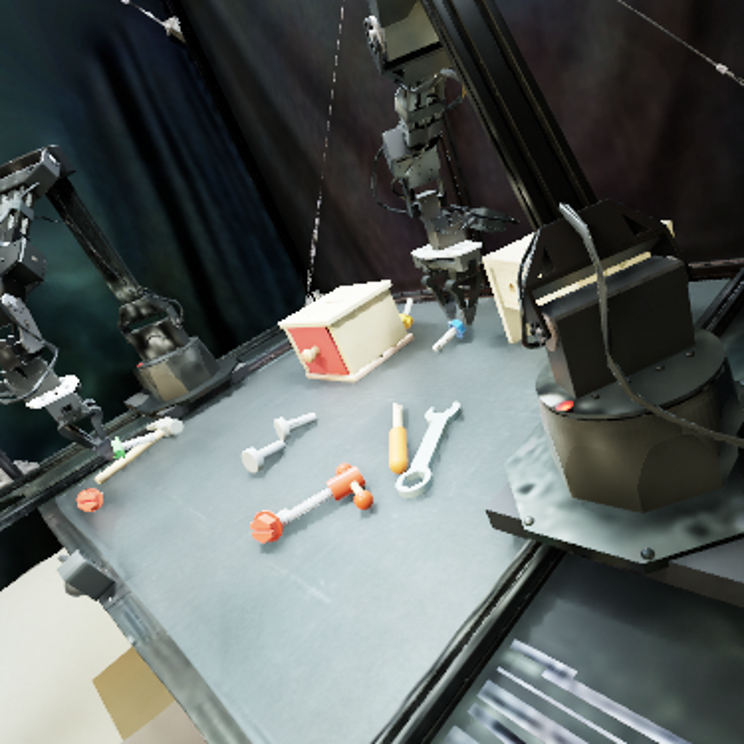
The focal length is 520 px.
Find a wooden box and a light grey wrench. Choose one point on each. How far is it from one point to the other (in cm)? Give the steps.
Wooden box: pixel (373, 324), depth ≈ 85.8 cm
Light grey wrench: pixel (437, 427), depth ≈ 59.6 cm
Gap in the image plane ≈ 19.5 cm
Depth gap = 85.8 − 59.6 = 26.2 cm
Straight-line distance = √(gap in the image plane² + depth gap²) = √(19.5² + 26.2²) = 32.7 cm
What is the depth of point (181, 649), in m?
0.44
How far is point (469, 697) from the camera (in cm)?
31.8
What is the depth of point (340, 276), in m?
1.27
